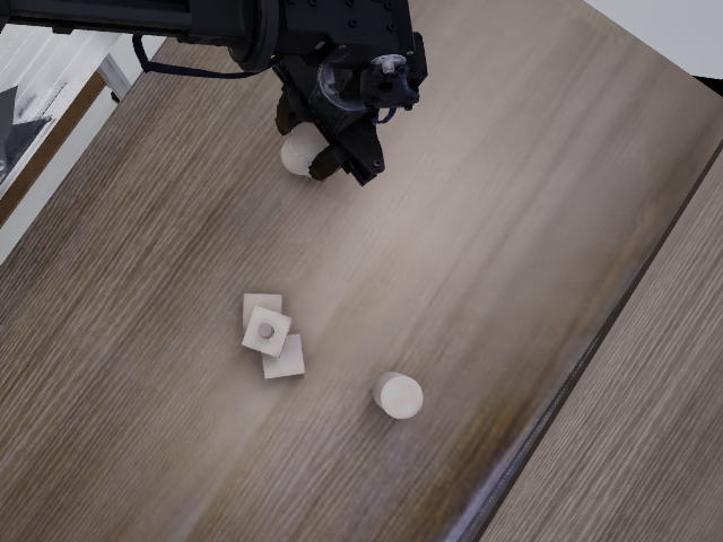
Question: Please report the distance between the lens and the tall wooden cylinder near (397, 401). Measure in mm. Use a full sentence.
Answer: The distance between the camera and the tall wooden cylinder near (397, 401) comes out to 722 mm.

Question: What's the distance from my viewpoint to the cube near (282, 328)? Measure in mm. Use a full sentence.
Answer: The camera is separated from the cube near (282, 328) by 754 mm.

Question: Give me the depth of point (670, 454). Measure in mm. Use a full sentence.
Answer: The picture puts point (670, 454) at a depth of 684 mm.

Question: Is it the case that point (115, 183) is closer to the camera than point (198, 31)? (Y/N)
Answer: N.

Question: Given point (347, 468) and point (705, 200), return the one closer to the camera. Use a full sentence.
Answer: Looking at point (347, 468) and point (705, 200), what sits nearer the lens is point (705, 200).

